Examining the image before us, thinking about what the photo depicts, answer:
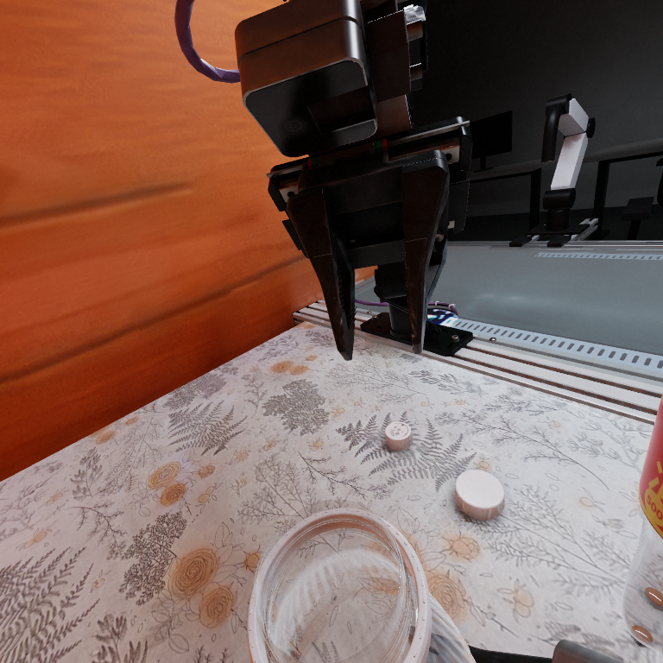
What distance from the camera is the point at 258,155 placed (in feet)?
2.16

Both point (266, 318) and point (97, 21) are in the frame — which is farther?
point (266, 318)

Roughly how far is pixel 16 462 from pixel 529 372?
30.16 inches

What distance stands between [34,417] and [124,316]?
203 mm

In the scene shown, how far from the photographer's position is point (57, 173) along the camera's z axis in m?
0.48

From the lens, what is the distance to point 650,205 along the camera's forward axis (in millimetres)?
1167

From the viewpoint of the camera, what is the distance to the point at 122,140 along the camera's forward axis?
51.5cm

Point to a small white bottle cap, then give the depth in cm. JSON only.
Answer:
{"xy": [403, 439], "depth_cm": 34.4}

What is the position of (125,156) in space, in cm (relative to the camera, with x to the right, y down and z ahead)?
(-33.0, -28.0, 52.2)

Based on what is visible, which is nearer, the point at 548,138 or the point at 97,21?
the point at 97,21

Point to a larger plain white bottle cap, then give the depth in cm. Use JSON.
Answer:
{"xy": [483, 493], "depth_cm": 27.2}

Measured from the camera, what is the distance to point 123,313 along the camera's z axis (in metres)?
0.56

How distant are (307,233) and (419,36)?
79 millimetres

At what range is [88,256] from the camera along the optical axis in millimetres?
518

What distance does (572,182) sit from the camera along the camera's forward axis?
851 mm

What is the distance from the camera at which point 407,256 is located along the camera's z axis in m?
0.14

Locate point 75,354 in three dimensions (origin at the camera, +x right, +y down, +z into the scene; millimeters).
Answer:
(-418, 37, 532)

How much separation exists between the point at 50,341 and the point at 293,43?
1.972ft

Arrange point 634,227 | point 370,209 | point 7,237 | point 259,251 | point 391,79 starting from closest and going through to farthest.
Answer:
point 391,79
point 370,209
point 7,237
point 259,251
point 634,227
